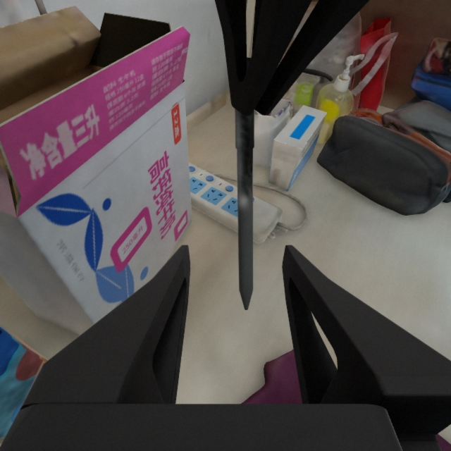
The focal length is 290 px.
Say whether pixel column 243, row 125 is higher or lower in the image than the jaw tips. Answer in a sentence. In the image, pixel column 243, row 125 appears higher than the jaw tips.
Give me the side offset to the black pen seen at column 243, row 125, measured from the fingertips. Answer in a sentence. The TCP must translate sideways to align with the black pen seen at column 243, row 125, by 0.005 metres right.
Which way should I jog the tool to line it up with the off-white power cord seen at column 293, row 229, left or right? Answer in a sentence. The lateral correction needed for the off-white power cord seen at column 293, row 229 is to the right.
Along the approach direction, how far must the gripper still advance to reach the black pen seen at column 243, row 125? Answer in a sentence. Along the tool axis, the black pen seen at column 243, row 125 sits beyond the tool tip by 0.058 metres.
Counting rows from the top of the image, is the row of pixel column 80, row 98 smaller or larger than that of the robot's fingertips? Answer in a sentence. The row number is smaller for pixel column 80, row 98.
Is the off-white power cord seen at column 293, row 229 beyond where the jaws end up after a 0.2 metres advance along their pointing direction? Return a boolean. true
